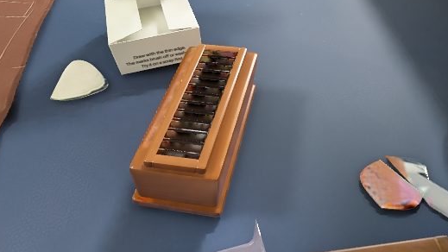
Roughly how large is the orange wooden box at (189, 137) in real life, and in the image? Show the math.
Actual size ≈ 14.4 cm
Endpoints: (170, 210), (215, 45)
Size in the image = √((215 - 170)² + (210 - 45)²) = 171 px
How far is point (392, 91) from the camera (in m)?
0.37
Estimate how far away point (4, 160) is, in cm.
29.0
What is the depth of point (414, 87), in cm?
37.7
